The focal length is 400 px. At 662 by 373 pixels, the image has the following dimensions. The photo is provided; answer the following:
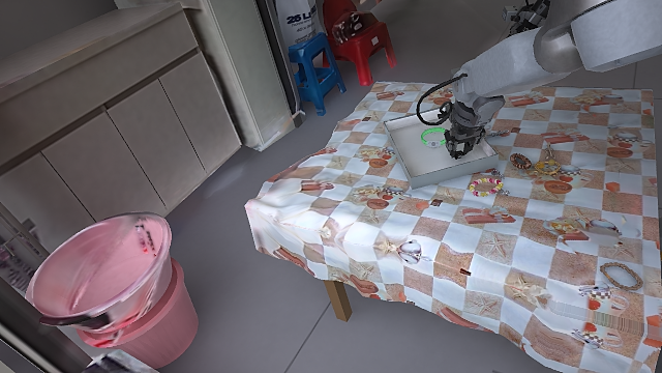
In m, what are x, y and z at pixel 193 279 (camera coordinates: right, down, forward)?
(-0.565, 0.381, 1.667)

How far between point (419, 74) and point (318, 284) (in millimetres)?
1747

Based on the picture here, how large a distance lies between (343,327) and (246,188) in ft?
3.305

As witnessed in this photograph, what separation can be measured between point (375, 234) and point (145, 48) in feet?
4.957

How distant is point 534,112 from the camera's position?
3.774ft

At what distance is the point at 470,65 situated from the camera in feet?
2.490

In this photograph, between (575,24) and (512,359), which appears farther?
(512,359)

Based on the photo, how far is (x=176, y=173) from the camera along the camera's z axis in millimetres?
2074

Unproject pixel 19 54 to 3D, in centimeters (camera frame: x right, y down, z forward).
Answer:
(-139.0, -58.8, 180.4)

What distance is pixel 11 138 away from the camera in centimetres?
144.6

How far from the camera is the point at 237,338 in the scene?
1399mm

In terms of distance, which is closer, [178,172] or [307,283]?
[307,283]

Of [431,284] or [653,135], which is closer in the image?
[431,284]

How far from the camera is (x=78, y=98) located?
5.301 feet

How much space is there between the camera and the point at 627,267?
71.3cm

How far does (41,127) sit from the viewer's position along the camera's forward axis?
1522mm

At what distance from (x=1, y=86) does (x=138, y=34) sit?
577 mm
